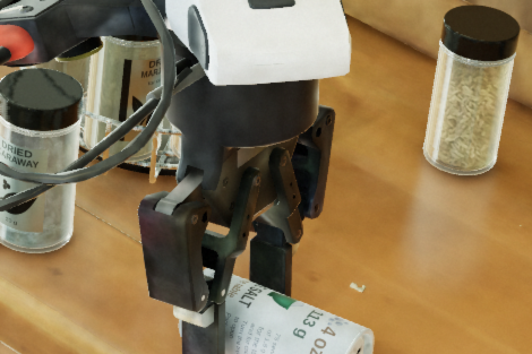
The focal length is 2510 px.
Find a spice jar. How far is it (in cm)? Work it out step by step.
Location: (448, 135)
Edges: (430, 104), (503, 116)
Size in pixels = sqrt((503 - 430)^2 + (116 - 104)^2) = 74 px
Physical size ≈ 4.3 cm
Distance from the camera = focal length * physical size / size in pixels = 2510 * 4.3 / 74 = 145.9 cm
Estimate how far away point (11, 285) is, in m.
1.304
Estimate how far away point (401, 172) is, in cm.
144.6
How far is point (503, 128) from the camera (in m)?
1.502
